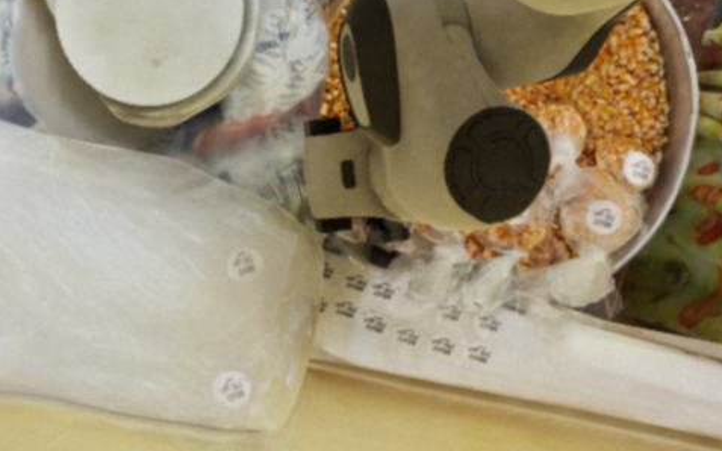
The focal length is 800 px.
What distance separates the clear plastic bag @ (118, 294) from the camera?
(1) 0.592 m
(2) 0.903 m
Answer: (1) 0.592 m
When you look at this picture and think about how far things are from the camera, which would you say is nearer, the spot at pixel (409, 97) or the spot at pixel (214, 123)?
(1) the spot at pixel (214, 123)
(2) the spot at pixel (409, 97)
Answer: (2) the spot at pixel (409, 97)
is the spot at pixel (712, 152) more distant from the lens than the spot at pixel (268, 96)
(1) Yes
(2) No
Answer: (1) Yes
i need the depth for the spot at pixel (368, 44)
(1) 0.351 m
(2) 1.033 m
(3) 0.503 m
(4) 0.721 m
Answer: (3) 0.503 m
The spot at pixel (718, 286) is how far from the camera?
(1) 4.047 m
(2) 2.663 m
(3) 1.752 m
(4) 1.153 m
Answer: (4) 1.153 m
